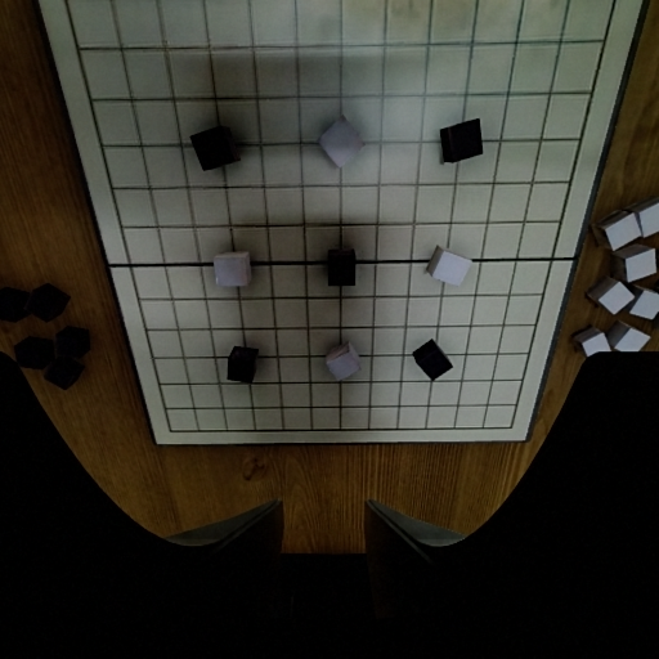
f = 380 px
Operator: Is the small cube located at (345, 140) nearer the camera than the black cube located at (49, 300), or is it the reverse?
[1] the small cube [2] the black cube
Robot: 1
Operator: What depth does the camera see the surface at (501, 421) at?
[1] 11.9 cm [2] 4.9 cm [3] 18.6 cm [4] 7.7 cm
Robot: 3
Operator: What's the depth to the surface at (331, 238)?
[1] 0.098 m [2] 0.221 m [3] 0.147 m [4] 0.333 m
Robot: 3
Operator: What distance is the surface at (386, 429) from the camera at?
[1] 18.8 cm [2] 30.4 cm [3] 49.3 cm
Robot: 1
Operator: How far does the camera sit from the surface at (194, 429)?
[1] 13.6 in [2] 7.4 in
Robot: 2
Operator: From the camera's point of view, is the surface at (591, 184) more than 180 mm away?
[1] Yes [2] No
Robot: 2
